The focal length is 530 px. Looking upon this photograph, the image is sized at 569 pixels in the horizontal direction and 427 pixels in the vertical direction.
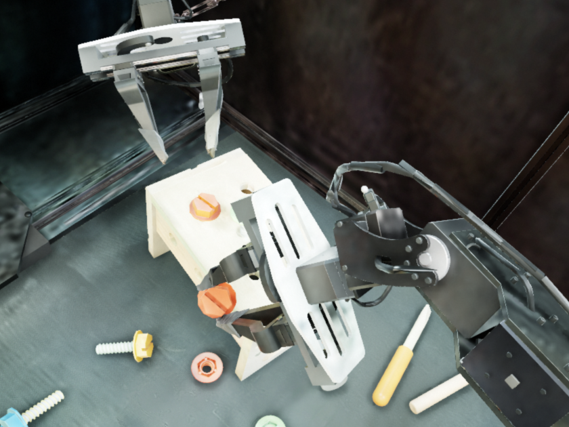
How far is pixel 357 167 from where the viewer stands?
295 millimetres

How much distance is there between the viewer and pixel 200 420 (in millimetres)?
574

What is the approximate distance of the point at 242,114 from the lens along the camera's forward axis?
32.90 inches

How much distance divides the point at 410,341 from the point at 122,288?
0.36m

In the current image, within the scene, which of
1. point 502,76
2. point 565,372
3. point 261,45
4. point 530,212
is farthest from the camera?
point 261,45

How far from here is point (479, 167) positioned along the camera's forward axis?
61.0 cm

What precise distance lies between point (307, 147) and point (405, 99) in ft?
0.66

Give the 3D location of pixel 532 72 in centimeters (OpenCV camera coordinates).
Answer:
(24.1, -13.8, 51.0)

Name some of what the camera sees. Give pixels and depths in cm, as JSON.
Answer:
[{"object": "yellow screw", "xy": [145, 348], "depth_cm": 59.0}, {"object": "hammer", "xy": [420, 402], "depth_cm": 61.0}, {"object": "screwdriver", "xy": [404, 354], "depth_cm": 63.8}, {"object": "blue screw", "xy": [10, 423], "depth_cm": 51.4}]

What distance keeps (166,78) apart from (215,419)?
1.804ft

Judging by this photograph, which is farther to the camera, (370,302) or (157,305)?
(157,305)

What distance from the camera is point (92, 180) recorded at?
71.9 cm

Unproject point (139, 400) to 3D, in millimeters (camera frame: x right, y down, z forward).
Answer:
(-154, 200, 575)

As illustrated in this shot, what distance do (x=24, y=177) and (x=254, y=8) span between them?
0.38 metres

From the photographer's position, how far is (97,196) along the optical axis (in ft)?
2.37

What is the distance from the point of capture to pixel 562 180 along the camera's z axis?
0.55 m

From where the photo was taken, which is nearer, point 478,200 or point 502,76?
point 502,76

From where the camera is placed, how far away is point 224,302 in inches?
18.09
